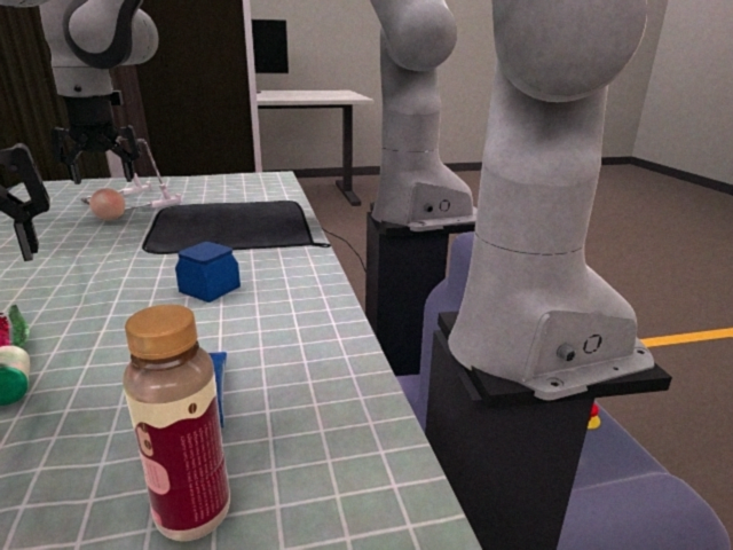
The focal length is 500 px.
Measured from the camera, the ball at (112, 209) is 97.5 centimetres away.
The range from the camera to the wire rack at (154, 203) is 107.5 centimetres.
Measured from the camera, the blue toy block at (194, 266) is 68.3 centimetres away.
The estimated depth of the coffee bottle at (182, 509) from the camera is 34.3 centimetres.
